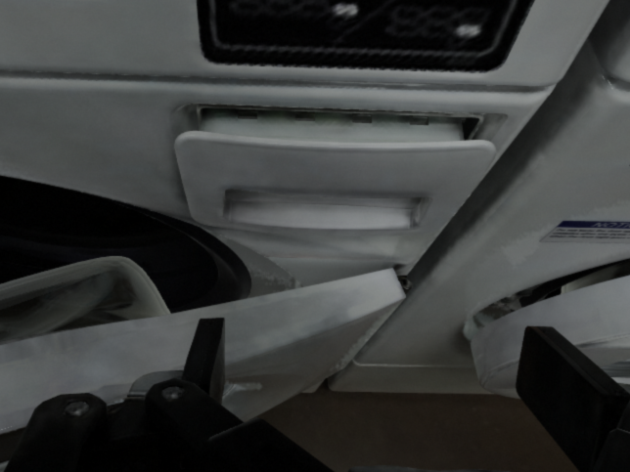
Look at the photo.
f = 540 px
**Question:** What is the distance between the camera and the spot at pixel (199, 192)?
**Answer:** The camera is 262 millimetres from the spot at pixel (199, 192).

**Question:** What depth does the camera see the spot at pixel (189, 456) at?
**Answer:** Maybe 97 millimetres.

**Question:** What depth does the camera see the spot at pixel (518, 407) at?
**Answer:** Somewhere near 1063 millimetres.

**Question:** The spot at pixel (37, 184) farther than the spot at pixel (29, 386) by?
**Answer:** About 553 millimetres further away.

